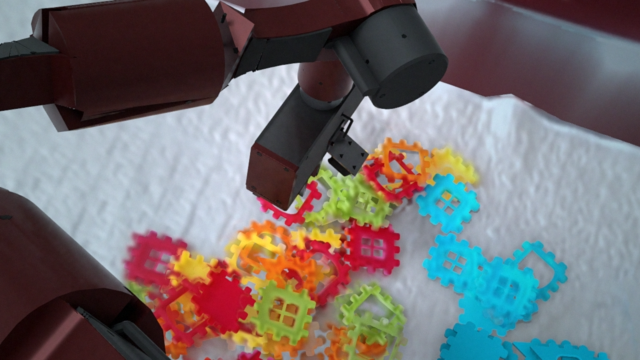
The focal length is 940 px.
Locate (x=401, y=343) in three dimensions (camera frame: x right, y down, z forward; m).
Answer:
(0.075, 0.149, 0.864)

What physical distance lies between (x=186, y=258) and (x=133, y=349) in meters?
0.523

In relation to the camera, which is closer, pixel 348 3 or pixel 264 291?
pixel 348 3

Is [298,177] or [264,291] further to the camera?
[264,291]

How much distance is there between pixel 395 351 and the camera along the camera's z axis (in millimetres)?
860

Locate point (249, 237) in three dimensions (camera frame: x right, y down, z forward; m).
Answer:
(-0.067, 0.055, 0.898)

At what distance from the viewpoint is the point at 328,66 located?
729mm

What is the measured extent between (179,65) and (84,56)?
0.187 feet

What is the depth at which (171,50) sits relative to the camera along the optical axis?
543 millimetres

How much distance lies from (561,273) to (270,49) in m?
0.456

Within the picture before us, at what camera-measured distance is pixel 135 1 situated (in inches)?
21.76

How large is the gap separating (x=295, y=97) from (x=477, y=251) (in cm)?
26.0

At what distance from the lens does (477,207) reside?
949mm

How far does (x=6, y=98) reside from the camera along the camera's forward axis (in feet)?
1.687

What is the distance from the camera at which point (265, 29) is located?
23.57 inches

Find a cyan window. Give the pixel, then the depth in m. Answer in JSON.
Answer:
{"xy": [474, 261], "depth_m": 0.921}

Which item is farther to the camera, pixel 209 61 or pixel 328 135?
pixel 328 135

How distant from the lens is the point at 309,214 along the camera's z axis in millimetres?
923
